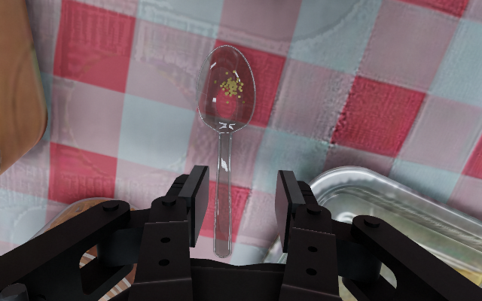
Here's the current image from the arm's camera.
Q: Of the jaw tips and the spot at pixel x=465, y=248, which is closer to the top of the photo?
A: The jaw tips
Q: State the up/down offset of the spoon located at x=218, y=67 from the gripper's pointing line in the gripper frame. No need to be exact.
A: 6 cm up
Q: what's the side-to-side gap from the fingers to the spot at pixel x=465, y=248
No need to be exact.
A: 15 cm right
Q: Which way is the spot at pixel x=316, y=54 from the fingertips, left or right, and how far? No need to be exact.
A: 4 cm right
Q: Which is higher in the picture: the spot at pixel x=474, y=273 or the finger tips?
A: The finger tips
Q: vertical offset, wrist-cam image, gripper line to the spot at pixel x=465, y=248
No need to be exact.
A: 6 cm down
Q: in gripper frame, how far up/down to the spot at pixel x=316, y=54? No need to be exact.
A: 6 cm up
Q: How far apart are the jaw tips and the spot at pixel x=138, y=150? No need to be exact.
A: 8 cm
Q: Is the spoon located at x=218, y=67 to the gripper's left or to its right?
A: Left
